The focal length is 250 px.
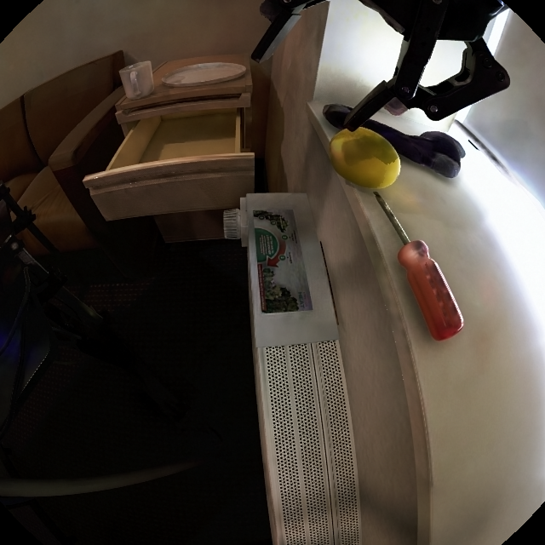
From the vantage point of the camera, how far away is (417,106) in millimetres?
98

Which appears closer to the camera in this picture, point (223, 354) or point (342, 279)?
point (342, 279)

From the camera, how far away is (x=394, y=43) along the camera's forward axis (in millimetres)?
262

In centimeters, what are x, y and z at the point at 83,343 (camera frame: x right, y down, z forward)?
(-50.2, 18.9, 49.8)

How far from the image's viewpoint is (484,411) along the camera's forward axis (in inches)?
4.91

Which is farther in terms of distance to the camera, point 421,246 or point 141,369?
point 141,369

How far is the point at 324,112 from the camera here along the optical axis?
315 millimetres

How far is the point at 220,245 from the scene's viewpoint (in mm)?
1138

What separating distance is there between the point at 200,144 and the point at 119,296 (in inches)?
29.87

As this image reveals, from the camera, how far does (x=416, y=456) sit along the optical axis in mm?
123

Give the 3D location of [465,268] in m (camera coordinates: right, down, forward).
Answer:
(0.199, -0.004, 0.199)

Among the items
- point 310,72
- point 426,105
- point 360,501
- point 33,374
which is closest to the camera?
point 426,105

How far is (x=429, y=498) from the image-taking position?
9.4cm

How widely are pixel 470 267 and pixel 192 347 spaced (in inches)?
36.03

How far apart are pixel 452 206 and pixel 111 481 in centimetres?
76.9

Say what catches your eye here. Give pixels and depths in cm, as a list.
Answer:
- plate (182, 80): 54.1 cm
- yellow lemon (358, 166): 20.2 cm
- red screwdriver (423, 271): 15.9 cm
- cup (134, 84): 41.1 cm

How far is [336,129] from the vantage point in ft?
1.038

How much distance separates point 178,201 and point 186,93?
0.314 m
